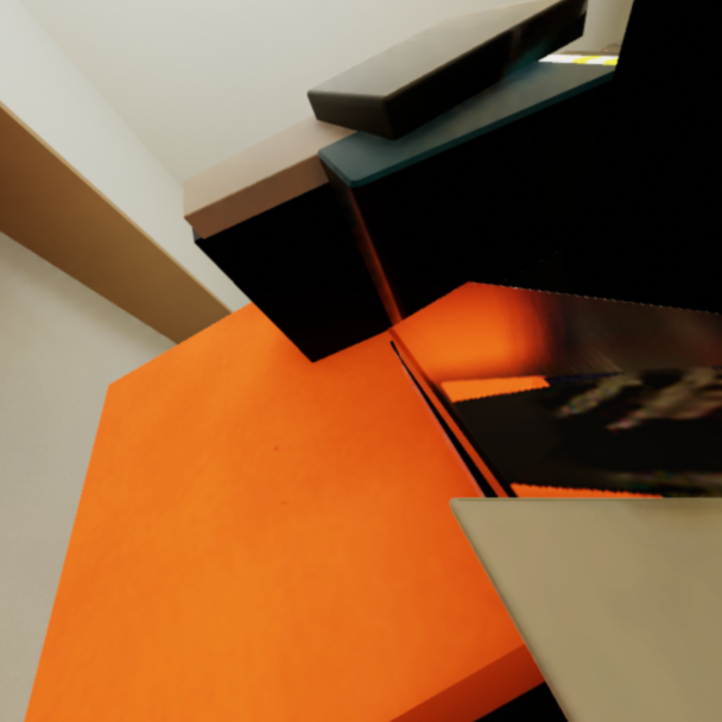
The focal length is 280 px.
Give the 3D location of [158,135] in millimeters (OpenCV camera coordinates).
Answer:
(-965, -1132, 1328)

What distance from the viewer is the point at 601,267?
94 millimetres

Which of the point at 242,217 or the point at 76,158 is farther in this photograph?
the point at 76,158

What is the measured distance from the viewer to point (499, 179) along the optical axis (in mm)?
93

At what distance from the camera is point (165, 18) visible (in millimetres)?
1063

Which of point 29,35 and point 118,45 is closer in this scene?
point 29,35

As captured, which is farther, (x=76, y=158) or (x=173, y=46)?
(x=173, y=46)

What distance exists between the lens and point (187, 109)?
4.219 ft

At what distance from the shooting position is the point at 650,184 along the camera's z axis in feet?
0.216

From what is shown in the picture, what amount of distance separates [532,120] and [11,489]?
598 millimetres

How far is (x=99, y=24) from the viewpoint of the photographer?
1033mm

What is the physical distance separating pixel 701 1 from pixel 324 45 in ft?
6.445

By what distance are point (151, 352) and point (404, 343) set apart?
790mm

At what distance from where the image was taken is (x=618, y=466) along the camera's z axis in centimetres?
5.9

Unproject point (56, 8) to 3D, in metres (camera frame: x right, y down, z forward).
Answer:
(-1.116, -1.334, 0.983)

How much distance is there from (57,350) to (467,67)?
0.686 meters

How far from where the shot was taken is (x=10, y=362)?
0.440 meters
